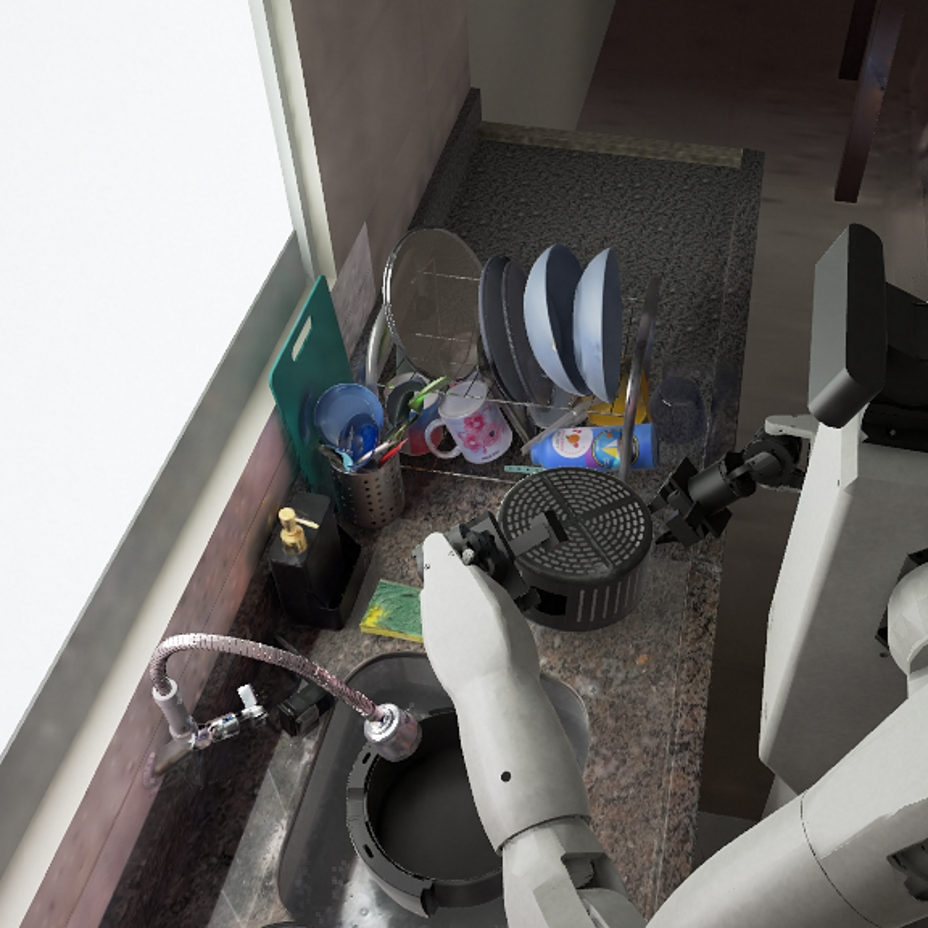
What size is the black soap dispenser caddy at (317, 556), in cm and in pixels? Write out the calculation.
Physical size ≈ 16.6 cm
Edges: (300, 624), (331, 507)
Size in pixels = √((331 − 300)² + (624 − 507)²) = 121 px
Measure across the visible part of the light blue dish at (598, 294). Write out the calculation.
Physical size ≈ 18.3 cm
Edges: (597, 256), (597, 395)
Size in pixels = 395 − 256 = 139 px
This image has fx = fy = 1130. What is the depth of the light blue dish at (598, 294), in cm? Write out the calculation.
Depth = focal length × physical size / size in pixels = 1130 × 18.3 / 139 = 148.8 cm
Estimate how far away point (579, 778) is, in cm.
107.1
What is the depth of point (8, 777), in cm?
102.4
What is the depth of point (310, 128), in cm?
142.9
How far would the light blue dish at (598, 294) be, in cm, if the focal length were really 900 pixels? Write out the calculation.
Depth = focal length × physical size / size in pixels = 900 × 18.3 / 139 = 118.5 cm
